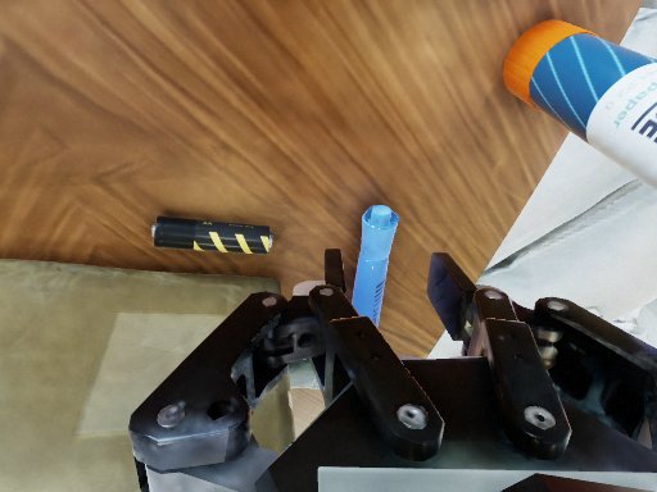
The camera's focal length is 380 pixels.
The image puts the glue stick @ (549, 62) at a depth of 12.5 cm.
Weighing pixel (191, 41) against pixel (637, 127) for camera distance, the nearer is pixel (637, 127).
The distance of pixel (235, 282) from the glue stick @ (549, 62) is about 15.7 cm.
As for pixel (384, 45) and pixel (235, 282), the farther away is pixel (235, 282).
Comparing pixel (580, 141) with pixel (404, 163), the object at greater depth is pixel (580, 141).
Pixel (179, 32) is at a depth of 12.1 cm.
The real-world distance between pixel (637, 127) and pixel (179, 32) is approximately 13.4 cm.
